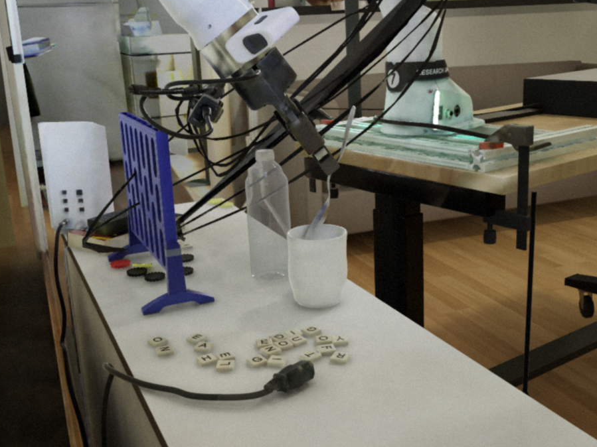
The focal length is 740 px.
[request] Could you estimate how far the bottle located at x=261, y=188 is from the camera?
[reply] 1.07 metres
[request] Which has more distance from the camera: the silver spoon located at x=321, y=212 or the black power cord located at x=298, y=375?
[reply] The silver spoon
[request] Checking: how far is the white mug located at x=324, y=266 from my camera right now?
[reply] 0.98 metres
